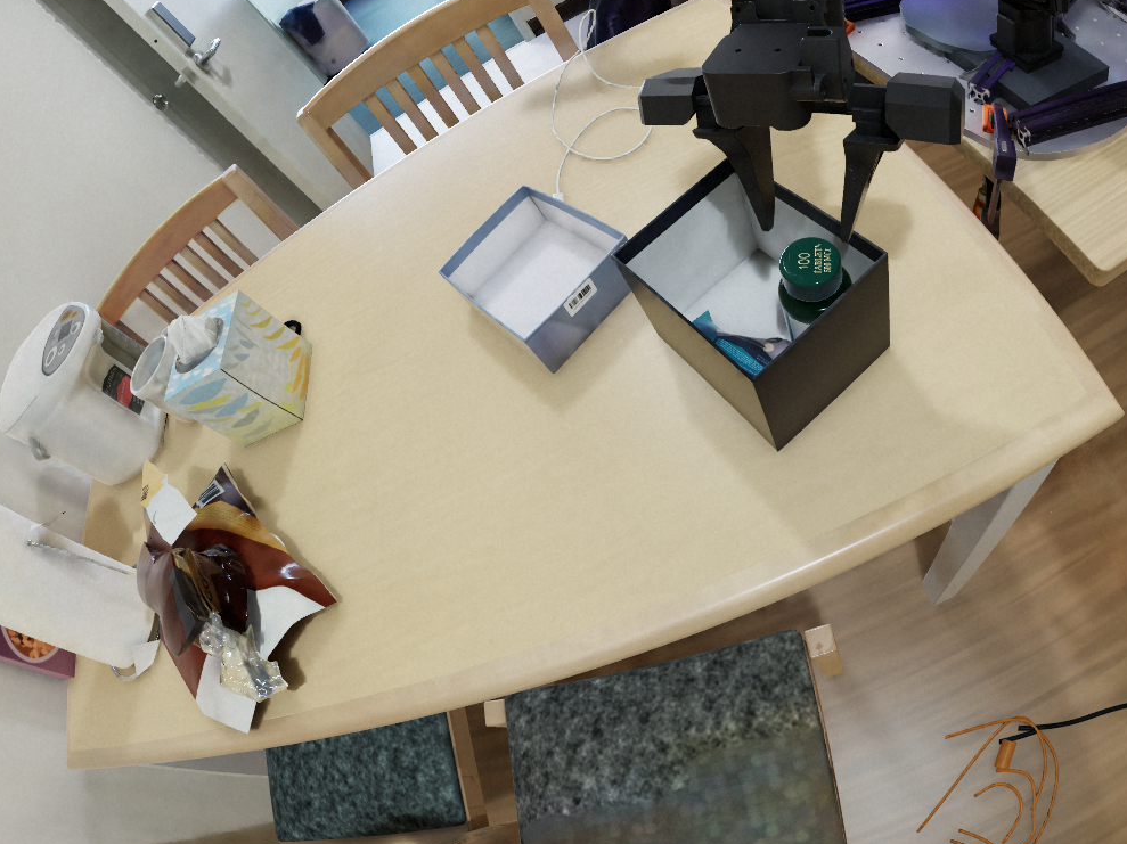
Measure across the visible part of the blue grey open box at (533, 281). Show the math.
Actual size ≈ 13.2 cm
Edge pixels: (494, 324), (593, 217)
Size in the image = √((593 - 494)² + (324 - 217)²) = 146 px
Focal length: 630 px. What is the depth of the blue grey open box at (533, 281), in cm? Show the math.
Depth = focal length · actual size / size in the image = 630 · 13.2 / 146 = 57.0 cm
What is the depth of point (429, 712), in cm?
46.9
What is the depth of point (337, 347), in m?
0.731
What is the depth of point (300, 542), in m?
0.612
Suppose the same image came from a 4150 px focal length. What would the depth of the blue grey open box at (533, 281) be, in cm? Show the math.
Depth = focal length · actual size / size in the image = 4150 · 13.2 / 146 = 375.2 cm
